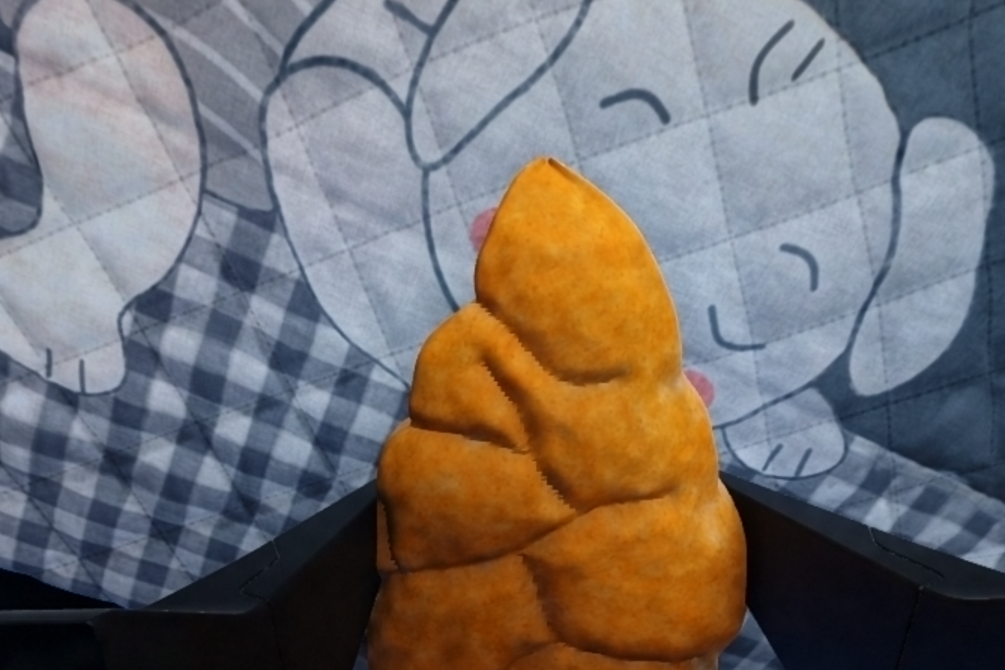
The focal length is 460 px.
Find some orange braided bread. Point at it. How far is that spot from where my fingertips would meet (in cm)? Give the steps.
Where the fingertips would meet: at (537, 496), depth ≈ 11.1 cm
Orange braided bread: at (516, 528), depth ≈ 8.3 cm
Ahead = object depth - fingertip depth = 8.3 - 11.1 = -2.8 cm
Right of the fingertips ≈ -0.7 cm
Down from the fingertips ≈ -0.1 cm
Total distance = √(ahead² + right² + down²) = √((-2.8)² + (-0.7)² + (-0.1)²) = 2.9 cm
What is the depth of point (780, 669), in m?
0.178
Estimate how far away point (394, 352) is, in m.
0.141
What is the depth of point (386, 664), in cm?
9.6
